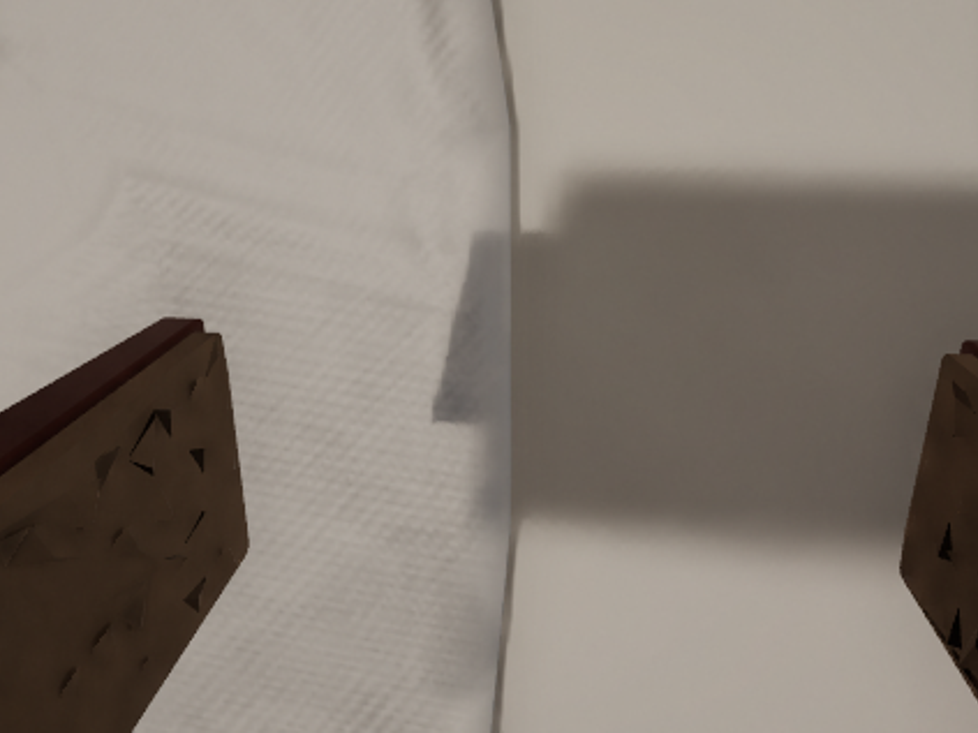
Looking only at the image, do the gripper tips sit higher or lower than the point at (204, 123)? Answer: lower
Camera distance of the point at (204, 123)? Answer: 11.2 centimetres
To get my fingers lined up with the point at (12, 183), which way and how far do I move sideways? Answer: left by 7.7 centimetres
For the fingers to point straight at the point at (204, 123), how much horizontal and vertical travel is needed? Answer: left by 5.1 centimetres, up by 2.5 centimetres
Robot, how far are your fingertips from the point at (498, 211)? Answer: 4.8 centimetres
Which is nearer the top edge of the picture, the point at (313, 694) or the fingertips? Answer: the fingertips
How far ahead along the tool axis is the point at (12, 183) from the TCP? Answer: 4.5 centimetres
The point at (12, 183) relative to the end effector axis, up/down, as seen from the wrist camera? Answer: up by 1.7 centimetres
